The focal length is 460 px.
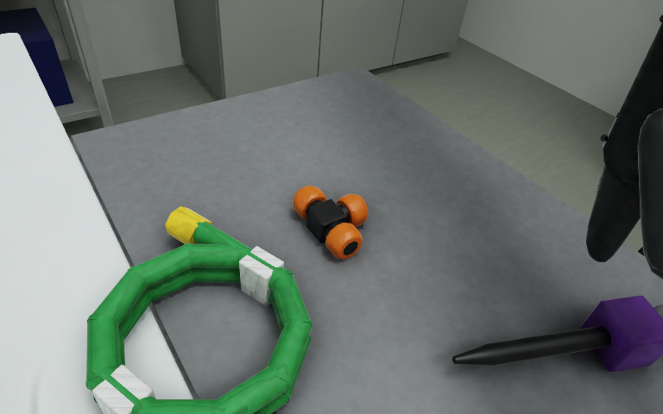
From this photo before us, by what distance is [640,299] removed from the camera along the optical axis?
205 mm

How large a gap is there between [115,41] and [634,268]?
1.943 meters

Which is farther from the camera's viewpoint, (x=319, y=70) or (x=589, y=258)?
(x=319, y=70)

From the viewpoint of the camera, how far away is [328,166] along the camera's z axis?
0.978 feet

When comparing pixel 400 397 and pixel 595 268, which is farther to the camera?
pixel 595 268

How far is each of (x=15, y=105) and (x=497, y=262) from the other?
0.336 metres

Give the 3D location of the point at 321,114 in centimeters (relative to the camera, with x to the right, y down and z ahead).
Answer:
(-0.8, -7.0, 34.6)

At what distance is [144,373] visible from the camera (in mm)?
186

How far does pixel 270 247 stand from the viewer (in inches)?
9.52

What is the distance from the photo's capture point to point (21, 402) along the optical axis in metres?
0.173

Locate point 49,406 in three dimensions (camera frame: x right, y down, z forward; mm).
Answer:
(-107, 76, 173)

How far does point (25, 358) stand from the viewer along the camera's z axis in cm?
18.6

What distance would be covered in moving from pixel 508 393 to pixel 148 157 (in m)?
0.241

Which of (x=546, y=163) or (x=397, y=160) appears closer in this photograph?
(x=397, y=160)

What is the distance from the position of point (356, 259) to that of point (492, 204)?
101mm

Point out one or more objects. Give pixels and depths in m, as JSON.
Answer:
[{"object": "hose", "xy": [148, 280], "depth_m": 0.197}, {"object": "tee", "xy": [331, 226], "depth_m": 0.237}]

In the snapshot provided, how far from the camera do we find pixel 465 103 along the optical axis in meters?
1.931

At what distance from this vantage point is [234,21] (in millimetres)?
1511
